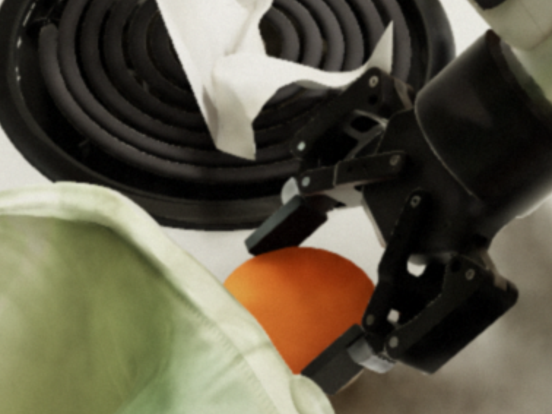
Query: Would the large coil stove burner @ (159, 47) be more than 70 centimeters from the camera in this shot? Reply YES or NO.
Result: YES
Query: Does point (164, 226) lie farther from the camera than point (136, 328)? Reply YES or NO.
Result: YES
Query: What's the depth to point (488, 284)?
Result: About 114 centimeters
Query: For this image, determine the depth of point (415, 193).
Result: About 117 centimeters
